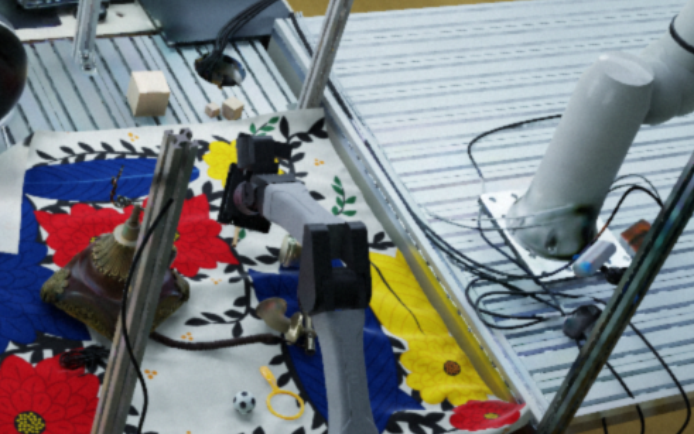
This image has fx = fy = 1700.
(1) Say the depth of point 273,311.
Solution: 2.73 metres
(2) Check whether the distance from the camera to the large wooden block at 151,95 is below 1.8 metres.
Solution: no
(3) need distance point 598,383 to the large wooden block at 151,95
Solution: 0.95 metres
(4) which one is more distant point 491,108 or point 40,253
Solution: point 491,108
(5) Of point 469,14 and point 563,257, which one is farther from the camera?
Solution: point 469,14
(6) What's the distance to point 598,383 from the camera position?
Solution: 2.78 metres
